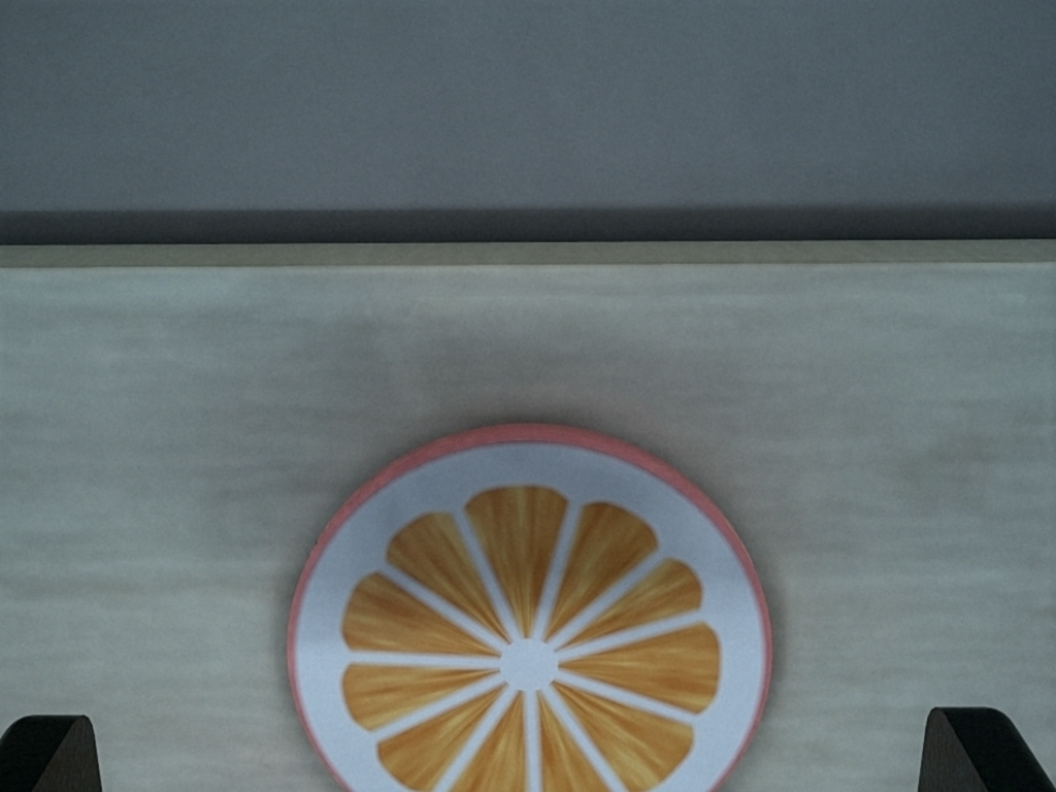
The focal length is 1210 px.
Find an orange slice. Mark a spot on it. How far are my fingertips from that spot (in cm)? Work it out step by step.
Where the fingertips would meet: at (511, 734), depth: about 12.0 cm
Orange slice: at (404, 637), depth: about 14.5 cm
Ahead = object depth - fingertip depth = 14.5 - 12.0 = 2.5 cm
Right of the fingertips: about -1.3 cm
Down from the fingertips: about -0.5 cm
Total distance = sqrt(ahead^2 + right^2 + down^2) = sqrt(2.5^2 + (-1.3)^2 + (-0.5)^2) = 2.9 cm
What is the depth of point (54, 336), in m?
0.140
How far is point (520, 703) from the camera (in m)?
0.147
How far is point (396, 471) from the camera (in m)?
0.139
